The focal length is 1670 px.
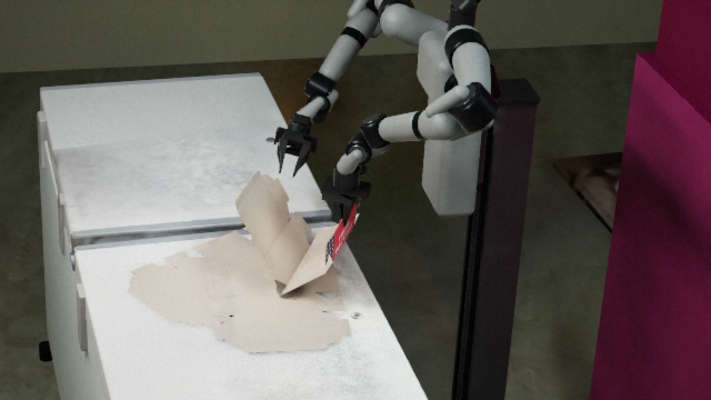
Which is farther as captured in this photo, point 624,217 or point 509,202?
point 624,217

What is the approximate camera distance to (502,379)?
4.220m

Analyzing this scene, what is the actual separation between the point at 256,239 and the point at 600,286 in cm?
203.3

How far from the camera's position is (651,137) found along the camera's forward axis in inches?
164.35

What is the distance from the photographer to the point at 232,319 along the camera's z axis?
364.2 cm

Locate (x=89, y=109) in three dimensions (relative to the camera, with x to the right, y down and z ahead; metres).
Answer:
(-0.720, -0.245, 4.531)

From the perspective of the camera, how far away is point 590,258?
5.652m

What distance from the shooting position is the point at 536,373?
16.502 ft

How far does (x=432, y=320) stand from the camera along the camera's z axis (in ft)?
17.265

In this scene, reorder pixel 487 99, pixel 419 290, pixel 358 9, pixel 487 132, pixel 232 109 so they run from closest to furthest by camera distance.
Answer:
pixel 487 99 → pixel 487 132 → pixel 358 9 → pixel 232 109 → pixel 419 290

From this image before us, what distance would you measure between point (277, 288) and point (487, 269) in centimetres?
57.0

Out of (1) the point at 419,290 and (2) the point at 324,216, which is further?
(1) the point at 419,290

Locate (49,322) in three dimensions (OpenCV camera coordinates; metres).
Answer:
(-0.890, 0.357, 4.866)

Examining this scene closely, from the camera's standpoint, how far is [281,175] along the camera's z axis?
4252 millimetres

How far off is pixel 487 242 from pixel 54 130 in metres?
1.211

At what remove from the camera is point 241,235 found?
397.0 cm

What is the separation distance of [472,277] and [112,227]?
0.874 metres
